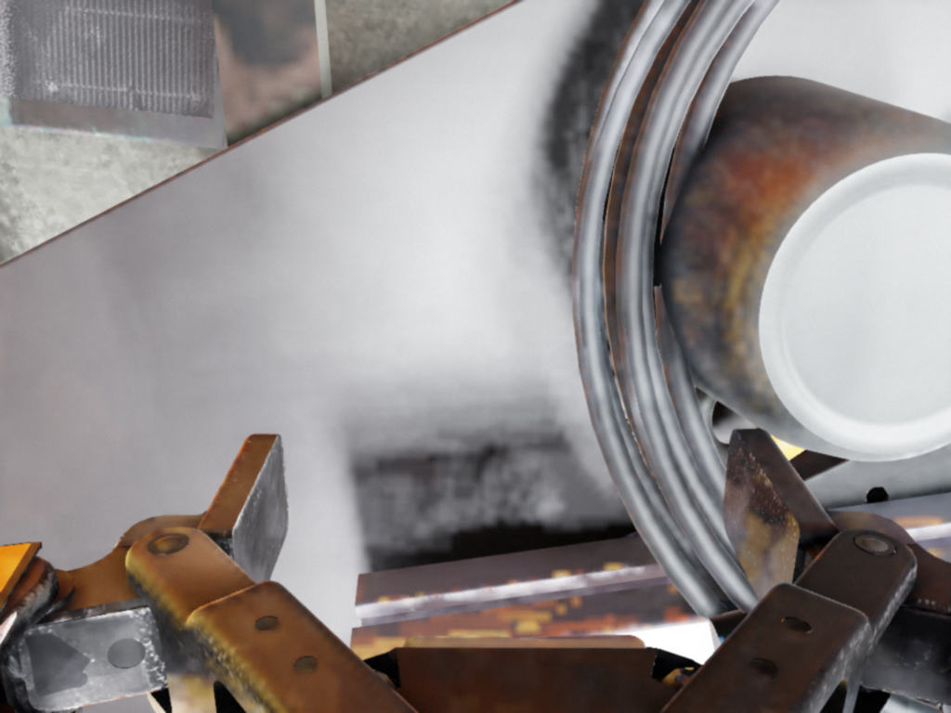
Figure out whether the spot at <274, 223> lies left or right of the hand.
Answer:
left
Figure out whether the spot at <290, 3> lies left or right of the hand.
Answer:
left
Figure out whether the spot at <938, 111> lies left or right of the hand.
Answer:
right
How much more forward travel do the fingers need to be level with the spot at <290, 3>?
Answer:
about 6.6cm
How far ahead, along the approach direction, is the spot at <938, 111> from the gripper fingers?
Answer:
about 5.8cm
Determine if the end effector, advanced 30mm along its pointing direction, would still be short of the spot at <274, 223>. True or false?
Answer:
true
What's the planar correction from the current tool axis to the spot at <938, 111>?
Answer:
10.8cm right, 6.4cm up
